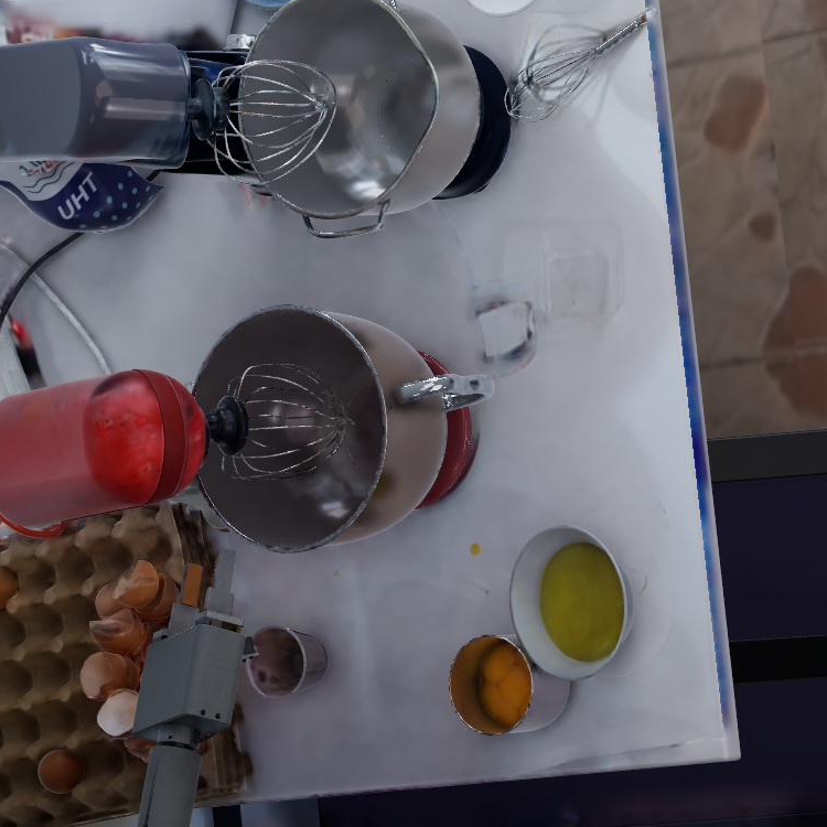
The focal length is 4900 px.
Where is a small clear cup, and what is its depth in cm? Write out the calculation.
Position in the image: (302, 669)
Edge pixels: (274, 700), (296, 630)
Size in pixels = sqrt((296 - 274)**2 + (700 - 630)**2) = 73 px
True size ~ 6.9 cm
Depth = focal length * true size / size in pixels = 4900 * 6.9 / 73 = 463.2 cm
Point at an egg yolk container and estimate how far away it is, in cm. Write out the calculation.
Position in the image: (507, 697)
Edge pixels: (458, 651), (543, 727)
Size in pixels = sqrt((543 - 458)**2 + (727 - 651)**2) = 114 px
True size ~ 10.4 cm
Depth = focal length * true size / size in pixels = 4900 * 10.4 / 114 = 447.0 cm
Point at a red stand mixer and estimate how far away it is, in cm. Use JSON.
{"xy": [76, 439], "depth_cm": 437.4}
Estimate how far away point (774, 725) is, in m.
5.173
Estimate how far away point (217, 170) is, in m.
4.582
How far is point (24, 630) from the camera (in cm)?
482.2
